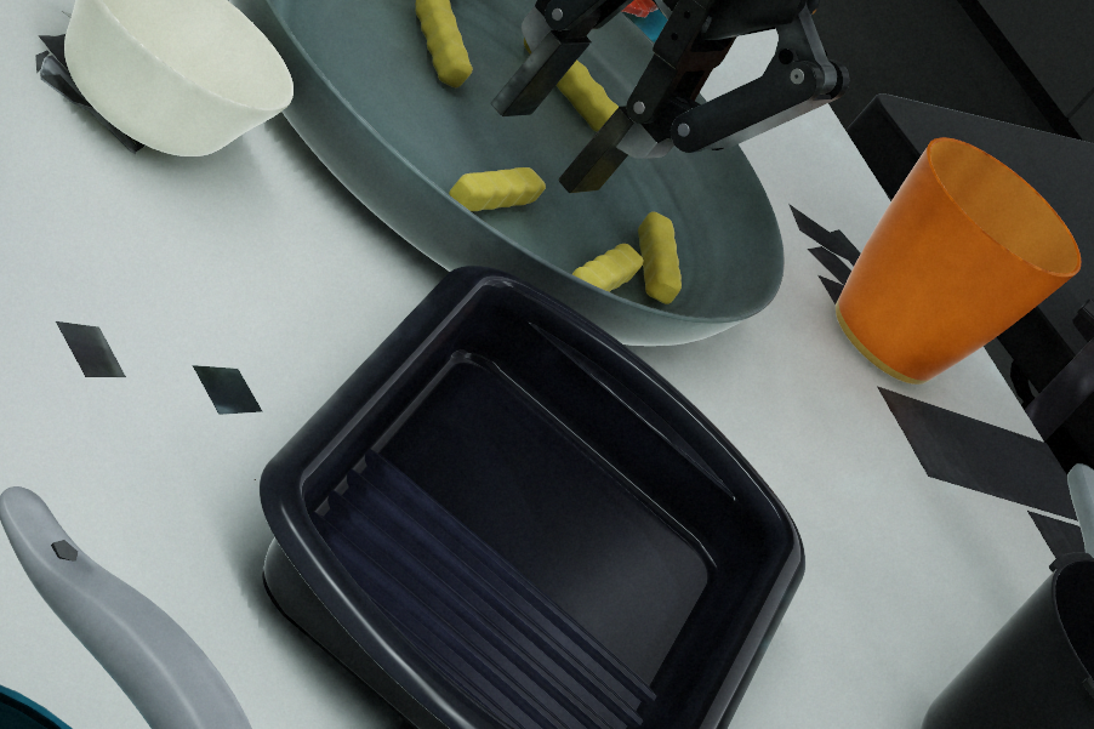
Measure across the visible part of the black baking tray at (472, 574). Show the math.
True span ~ 15.3 cm
Opposite edges: (343, 384), (732, 719)
Span in pixels = sqrt((732 - 343)**2 + (719 - 384)**2) = 513 px
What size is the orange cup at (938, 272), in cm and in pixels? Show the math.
True span ~ 10.1 cm
Opposite edges: (859, 351), (1028, 183)
Span in pixels = sqrt((1028 - 859)**2 + (351 - 183)**2) = 238 px
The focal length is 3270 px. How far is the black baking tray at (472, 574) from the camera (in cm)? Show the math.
Distance from the camera = focal length * true span / span in pixels = 3270 * 15.3 / 513 = 97.5 cm
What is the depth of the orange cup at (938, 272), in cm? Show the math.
Distance from the camera = focal length * true span / span in pixels = 3270 * 10.1 / 238 = 138.8 cm
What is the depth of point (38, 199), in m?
1.010
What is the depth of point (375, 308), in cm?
109.3
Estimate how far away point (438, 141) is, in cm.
119.7
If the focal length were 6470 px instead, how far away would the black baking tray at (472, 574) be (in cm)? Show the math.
Distance from the camera = focal length * true span / span in pixels = 6470 * 15.3 / 513 = 193.0 cm
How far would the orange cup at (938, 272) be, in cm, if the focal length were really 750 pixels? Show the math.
Distance from the camera = focal length * true span / span in pixels = 750 * 10.1 / 238 = 31.8 cm
